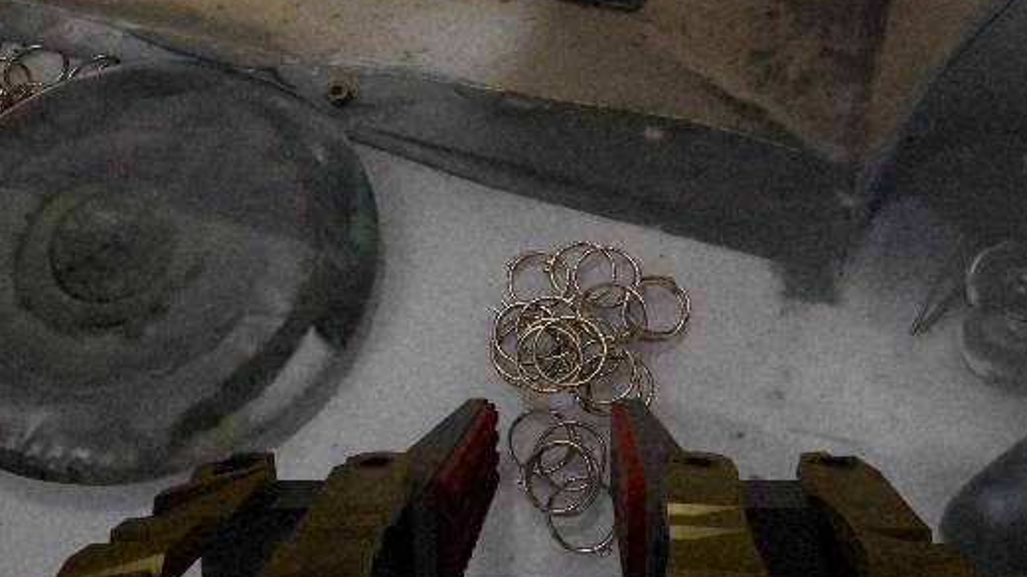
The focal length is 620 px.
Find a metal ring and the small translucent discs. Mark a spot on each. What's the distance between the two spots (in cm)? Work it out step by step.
Metal ring: at (601, 336), depth ≈ 16.0 cm
Small translucent discs: at (1000, 340), depth ≈ 17.0 cm
Offset across the image ≈ 11.0 cm
Depth offset = 17.0 - 16.0 = 1.0 cm
Total distance = sqrt(offset across the image^2 + depth offset^2) = sqrt(11.0^2 + 1.0^2) = 11.0 cm
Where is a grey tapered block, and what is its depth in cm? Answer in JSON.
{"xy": [1026, 552], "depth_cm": 13.4}
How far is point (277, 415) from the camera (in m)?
0.162
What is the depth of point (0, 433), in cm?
15.2
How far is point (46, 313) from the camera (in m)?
0.161
